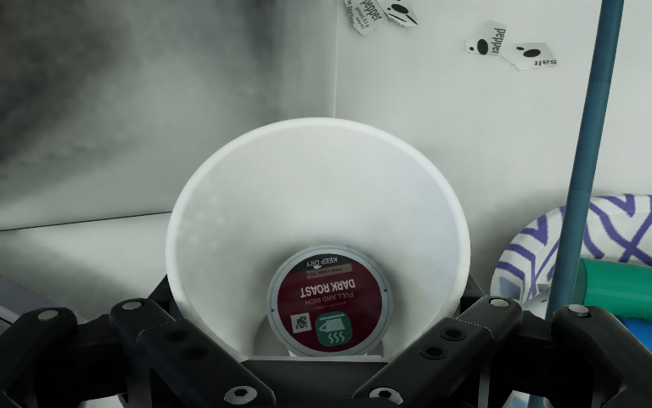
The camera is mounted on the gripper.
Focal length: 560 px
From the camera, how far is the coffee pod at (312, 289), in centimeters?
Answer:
22.0 cm
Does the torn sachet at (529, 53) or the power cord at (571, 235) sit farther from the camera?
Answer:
the torn sachet
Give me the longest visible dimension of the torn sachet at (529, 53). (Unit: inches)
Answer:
1.3 in
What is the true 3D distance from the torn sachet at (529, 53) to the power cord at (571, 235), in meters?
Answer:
0.194 m
